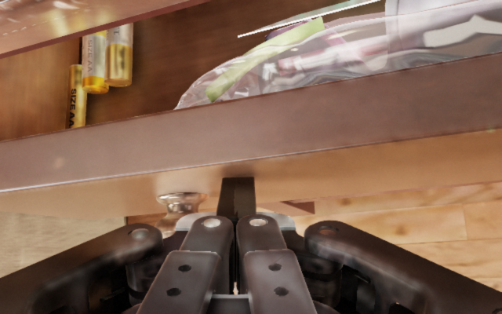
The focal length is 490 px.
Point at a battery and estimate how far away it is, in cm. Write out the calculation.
Pixel: (113, 61)
Edge pixels: (105, 54), (132, 55)
Apparent size = √((132 - 105)² + (55 - 54)²) = 27 px
Actual size ≈ 1.4 cm
Distance from the camera = focal length · actual size / apparent size = 490 · 1.4 / 27 = 25.4 cm
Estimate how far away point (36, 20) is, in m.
0.12
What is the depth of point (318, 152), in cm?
14.3
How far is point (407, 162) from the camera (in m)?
0.17
